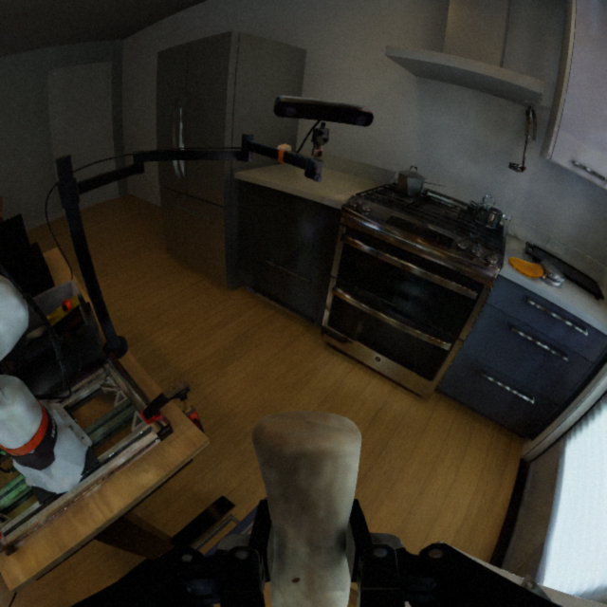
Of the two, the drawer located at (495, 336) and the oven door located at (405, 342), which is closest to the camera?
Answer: the drawer
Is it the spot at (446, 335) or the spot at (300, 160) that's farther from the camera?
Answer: the spot at (446, 335)
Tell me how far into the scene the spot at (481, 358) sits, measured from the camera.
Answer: around 1.30 m
